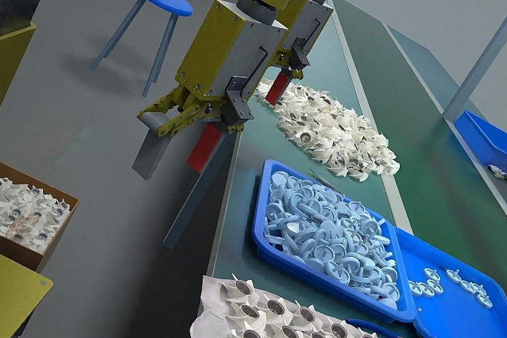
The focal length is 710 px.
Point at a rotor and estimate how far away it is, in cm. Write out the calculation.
Location: (239, 295)
Edges: (223, 285), (259, 298)
Apparent span = sqrt((259 - 223)**2 + (298 - 285)**2) = 38 px
Real span ~ 4.5 cm
Distance = focal length * real span / apparent span = 710 * 4.5 / 38 = 84.1 cm
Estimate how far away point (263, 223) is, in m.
1.001
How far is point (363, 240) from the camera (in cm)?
111.0
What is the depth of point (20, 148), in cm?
237.3
